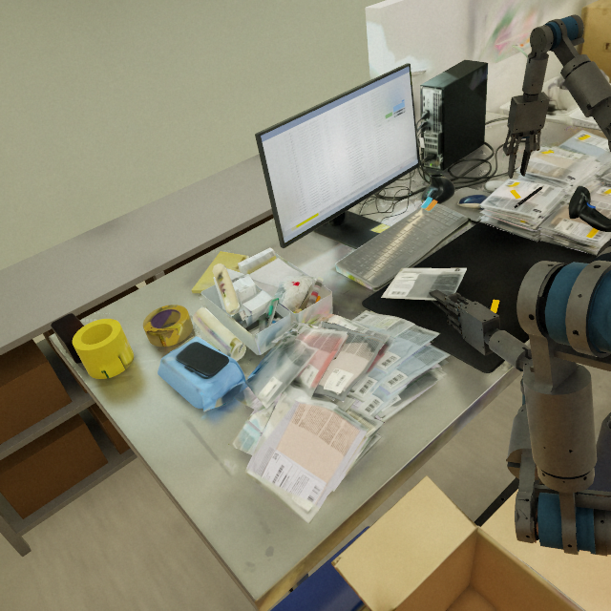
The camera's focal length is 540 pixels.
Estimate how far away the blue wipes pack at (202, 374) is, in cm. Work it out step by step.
Physical size: about 13.2 cm
Endpoints: (183, 396), (222, 352)
Size in the image = sqrt((222 - 183)^2 + (396 - 352)^2) = 59 px
Distance from the camera = focal length * physical size / size in the image = 540 * 13.2 / 59 = 120.8 cm
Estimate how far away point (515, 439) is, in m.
0.853
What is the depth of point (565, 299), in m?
0.541
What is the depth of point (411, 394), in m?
1.132
